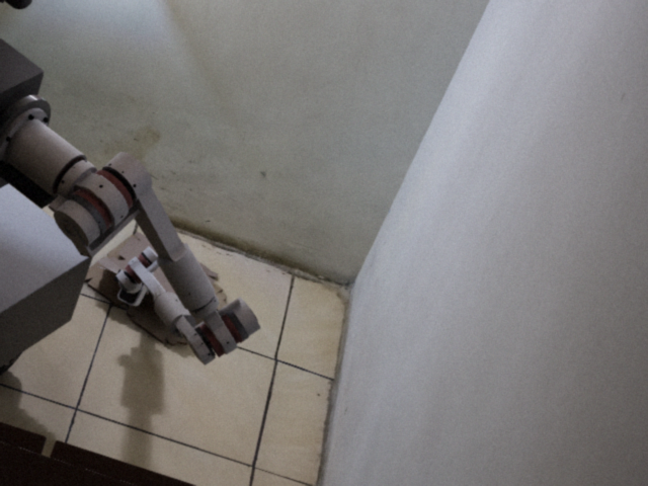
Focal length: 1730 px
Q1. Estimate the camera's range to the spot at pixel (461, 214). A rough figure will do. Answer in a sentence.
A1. In this image, the depth of the spot at pixel (461, 214) is roughly 324cm.

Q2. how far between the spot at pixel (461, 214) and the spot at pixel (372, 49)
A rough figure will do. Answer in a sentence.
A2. The vector from the spot at pixel (461, 214) to the spot at pixel (372, 49) has a length of 72cm.

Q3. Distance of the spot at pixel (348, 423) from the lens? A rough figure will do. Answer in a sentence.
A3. Measured from the camera, the spot at pixel (348, 423) is 366cm away.

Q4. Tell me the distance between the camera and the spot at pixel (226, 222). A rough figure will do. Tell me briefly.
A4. The depth of the spot at pixel (226, 222) is 419cm.

